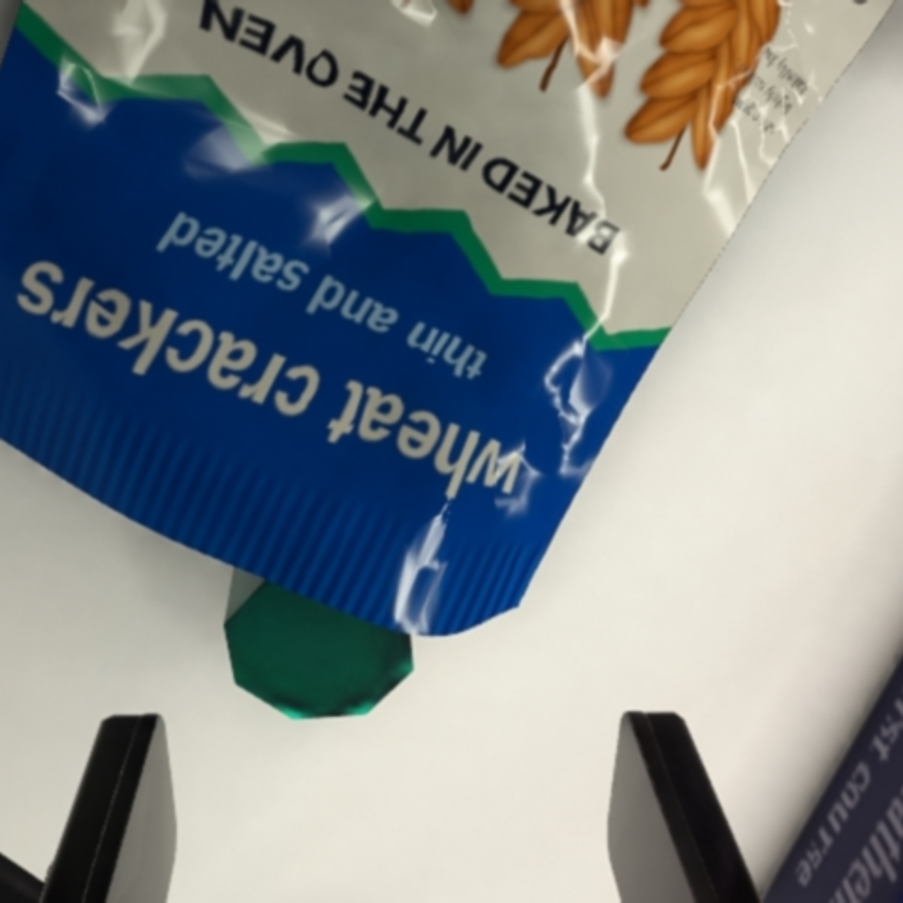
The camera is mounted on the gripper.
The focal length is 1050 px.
(1) What side-to-side motion aligns the claw with point (646, 687)?
Solution: right 72 mm
(2) vertical gripper-frame offset to point (382, 29)?
Solution: up 75 mm
(3) What is the forward (approach-axis) distance from the jaw tips to point (621, 704)?
Solution: 120 mm
(4) Should the hand be moved left or right to match up with point (621, 704)?
Solution: right
